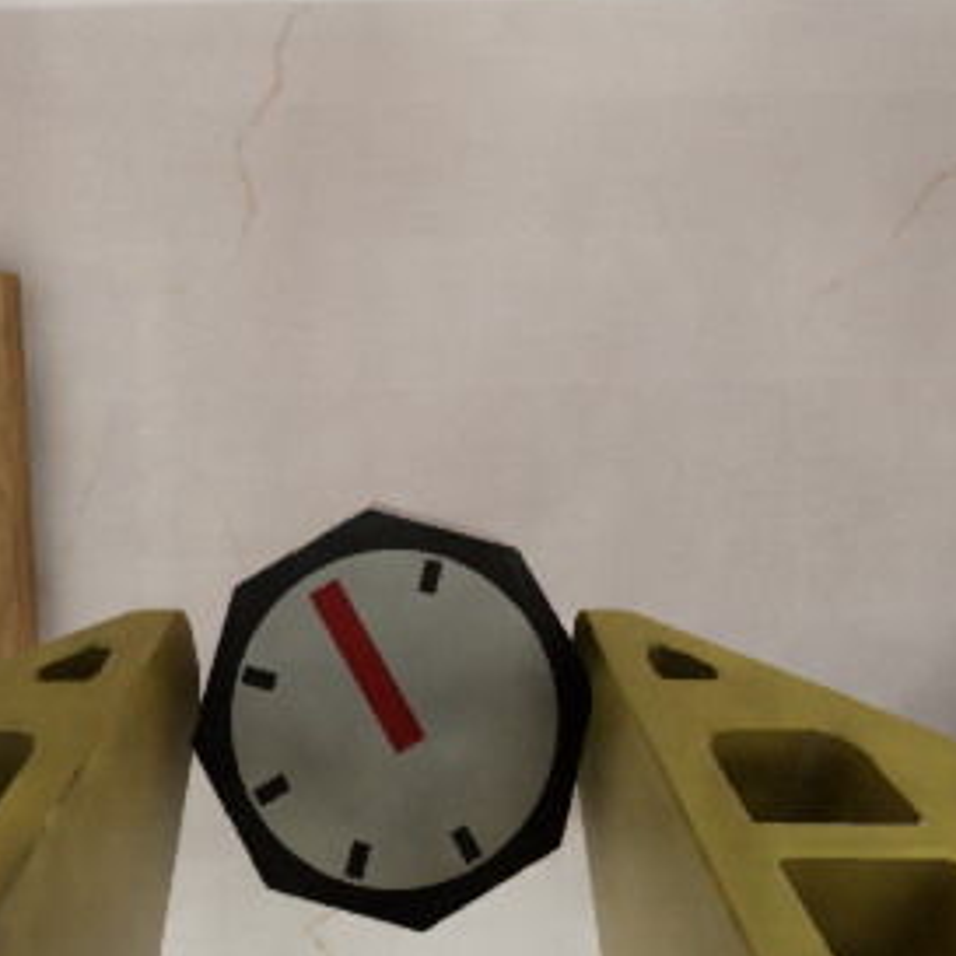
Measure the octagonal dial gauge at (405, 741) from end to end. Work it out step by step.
Physical size ≈ 3.4 cm
Endpoints: (293, 550), (492, 888)
Size in the image = √((492 - 293)² + (888 - 550)²) = 392 px
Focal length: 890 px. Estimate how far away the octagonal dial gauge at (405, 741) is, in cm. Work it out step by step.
Distance from the camera = focal length × physical size / size in the image = 890 × 3.4 / 392 = 7.7 cm
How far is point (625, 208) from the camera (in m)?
0.28
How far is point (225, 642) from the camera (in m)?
0.08
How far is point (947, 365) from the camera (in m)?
0.28
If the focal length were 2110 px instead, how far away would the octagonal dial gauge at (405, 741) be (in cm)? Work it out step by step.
Distance from the camera = focal length × physical size / size in the image = 2110 × 3.4 / 392 = 18.3 cm
